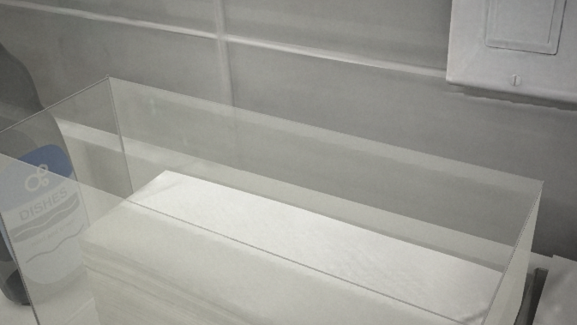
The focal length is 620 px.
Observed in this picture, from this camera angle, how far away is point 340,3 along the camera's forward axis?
343 millimetres

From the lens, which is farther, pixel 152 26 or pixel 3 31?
pixel 3 31

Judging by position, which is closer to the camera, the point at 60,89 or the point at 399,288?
the point at 399,288

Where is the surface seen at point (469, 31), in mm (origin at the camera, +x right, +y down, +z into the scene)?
(89, -64, 304)

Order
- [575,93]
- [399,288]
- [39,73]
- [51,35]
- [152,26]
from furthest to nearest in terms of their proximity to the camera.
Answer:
1. [39,73]
2. [51,35]
3. [152,26]
4. [399,288]
5. [575,93]

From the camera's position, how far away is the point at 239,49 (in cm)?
39.7

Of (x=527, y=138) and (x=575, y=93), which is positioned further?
(x=527, y=138)

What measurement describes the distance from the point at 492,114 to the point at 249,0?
0.16m

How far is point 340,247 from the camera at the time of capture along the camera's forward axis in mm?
343

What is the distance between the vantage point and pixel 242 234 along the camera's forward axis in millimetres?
358

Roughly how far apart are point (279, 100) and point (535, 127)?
15.7 centimetres

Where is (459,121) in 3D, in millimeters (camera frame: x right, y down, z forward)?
(94, -23, 340)

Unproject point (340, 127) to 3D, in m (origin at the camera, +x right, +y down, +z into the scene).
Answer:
(0.032, -0.022, 0.384)

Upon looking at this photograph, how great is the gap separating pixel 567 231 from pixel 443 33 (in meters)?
0.13

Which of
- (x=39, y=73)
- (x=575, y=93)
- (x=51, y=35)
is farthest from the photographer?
(x=39, y=73)

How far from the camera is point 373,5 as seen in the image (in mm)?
334

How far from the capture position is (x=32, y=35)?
1.651 ft

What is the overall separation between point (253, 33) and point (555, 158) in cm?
18.9

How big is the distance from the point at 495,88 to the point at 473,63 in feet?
0.06

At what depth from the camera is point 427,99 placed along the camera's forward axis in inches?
13.54

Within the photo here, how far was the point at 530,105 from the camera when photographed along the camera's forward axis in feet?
1.03

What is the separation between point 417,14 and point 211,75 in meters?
0.15

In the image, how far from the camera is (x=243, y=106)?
41.9 cm
